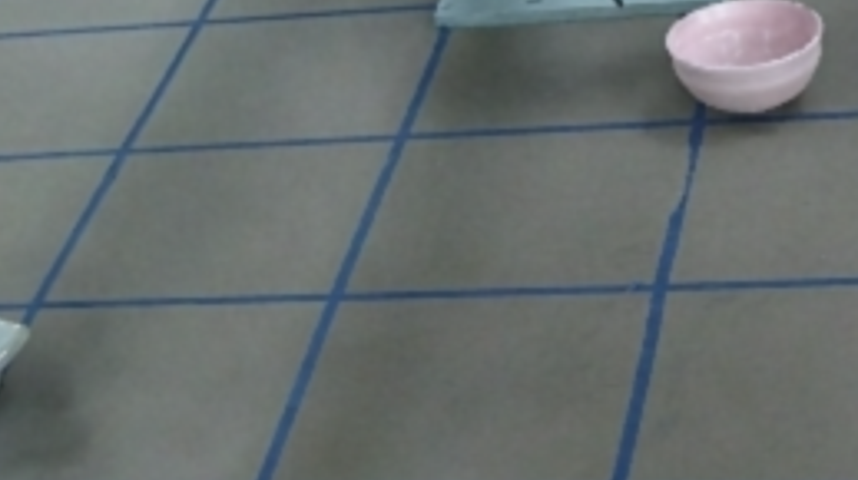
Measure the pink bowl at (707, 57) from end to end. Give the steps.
True size ≈ 11.9 cm
Edge pixels: (669, 54), (820, 54)
Apparent size = 820 - 669 = 151 px
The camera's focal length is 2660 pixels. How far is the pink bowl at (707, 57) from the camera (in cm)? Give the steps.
Distance from the camera = focal length · true size / apparent size = 2660 · 11.9 / 151 = 209.6 cm
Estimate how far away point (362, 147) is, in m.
2.163
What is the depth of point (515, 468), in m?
1.723
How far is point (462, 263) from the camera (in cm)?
196.7
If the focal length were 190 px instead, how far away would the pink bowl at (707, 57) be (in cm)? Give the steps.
Distance from the camera = focal length · true size / apparent size = 190 · 11.9 / 151 = 15.0 cm
